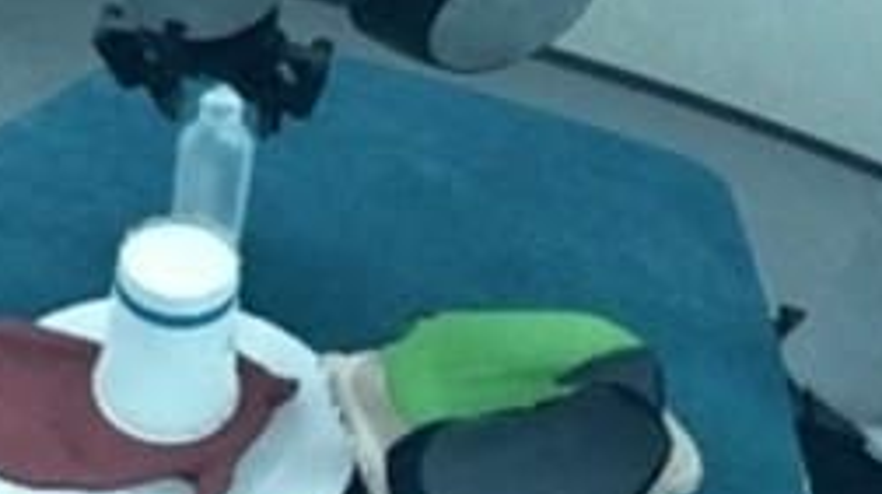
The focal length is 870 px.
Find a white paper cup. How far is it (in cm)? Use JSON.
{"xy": [173, 317], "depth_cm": 34.9}
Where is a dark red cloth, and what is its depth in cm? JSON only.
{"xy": [29, 418], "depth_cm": 40.8}
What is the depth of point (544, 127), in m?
0.938
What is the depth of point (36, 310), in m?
0.506
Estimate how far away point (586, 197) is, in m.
0.802
